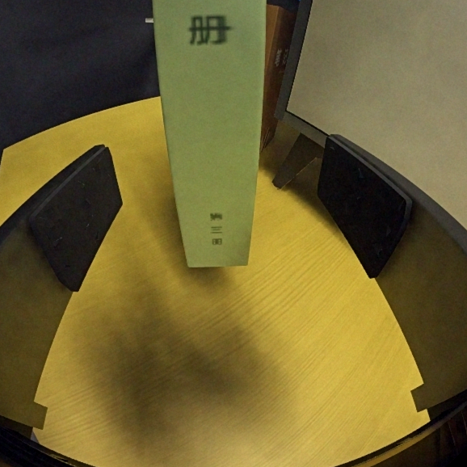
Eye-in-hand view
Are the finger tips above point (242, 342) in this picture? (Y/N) Y
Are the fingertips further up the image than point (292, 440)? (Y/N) Y
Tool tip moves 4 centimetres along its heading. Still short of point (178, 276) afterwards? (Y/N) Y
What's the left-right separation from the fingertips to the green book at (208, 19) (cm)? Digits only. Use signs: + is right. -0.3
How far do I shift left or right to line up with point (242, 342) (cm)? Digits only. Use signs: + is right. 2.4
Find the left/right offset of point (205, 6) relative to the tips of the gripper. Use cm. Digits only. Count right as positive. -0.4
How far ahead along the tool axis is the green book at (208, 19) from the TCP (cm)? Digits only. 1.6
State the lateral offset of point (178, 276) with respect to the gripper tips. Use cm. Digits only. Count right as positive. -4.4
